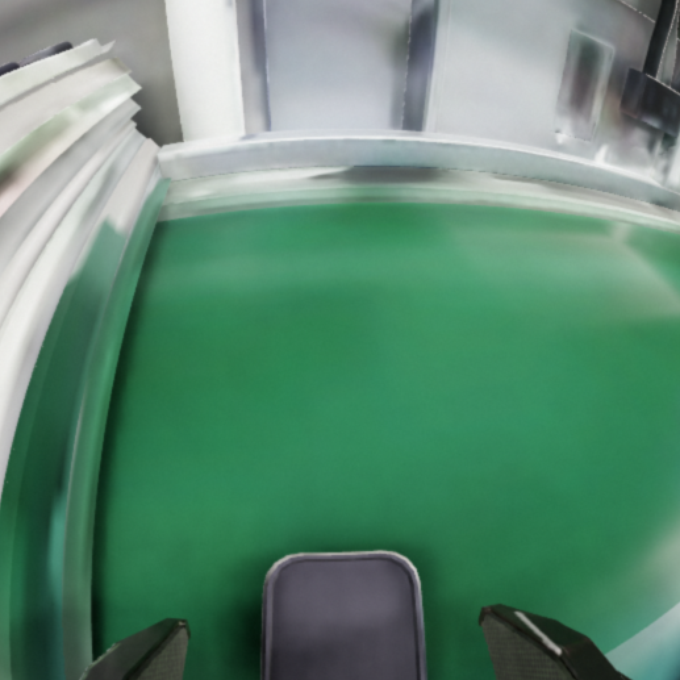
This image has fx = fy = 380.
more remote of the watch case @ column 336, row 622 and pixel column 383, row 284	pixel column 383, row 284
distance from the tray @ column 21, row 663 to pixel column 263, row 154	0.291 meters
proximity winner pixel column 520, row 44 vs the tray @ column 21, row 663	the tray @ column 21, row 663
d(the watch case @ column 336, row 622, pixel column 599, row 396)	0.142 meters
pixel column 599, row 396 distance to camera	0.144 meters
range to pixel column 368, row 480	0.116 meters
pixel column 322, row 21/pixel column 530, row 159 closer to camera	pixel column 322, row 21
